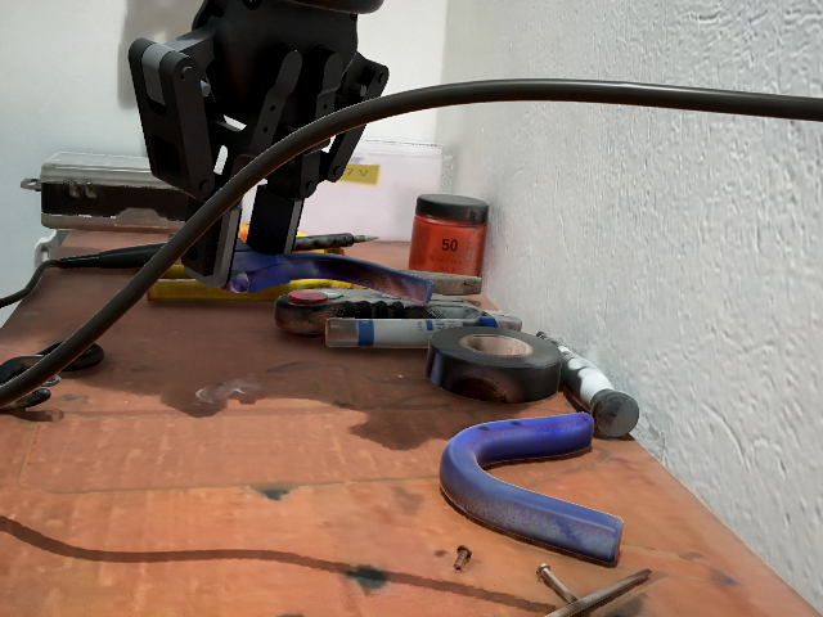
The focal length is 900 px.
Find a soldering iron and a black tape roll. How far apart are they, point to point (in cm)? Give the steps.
Soldering iron: at (145, 252), depth ≈ 62.6 cm
Black tape roll: at (533, 368), depth ≈ 44.5 cm
Gap in the image plane ≈ 25.4 cm
Depth gap = 62.6 - 44.5 = 18.1 cm
Total distance = sqrt(gap in the image plane^2 + depth gap^2) = sqrt(25.4^2 + 18.1^2) = 31.2 cm
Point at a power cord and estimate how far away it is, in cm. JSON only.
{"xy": [305, 140], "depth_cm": 22.6}
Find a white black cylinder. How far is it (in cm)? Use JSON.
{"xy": [601, 396], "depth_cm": 41.1}
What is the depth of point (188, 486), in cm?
33.3
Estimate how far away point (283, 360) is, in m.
0.478
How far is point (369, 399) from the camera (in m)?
0.436
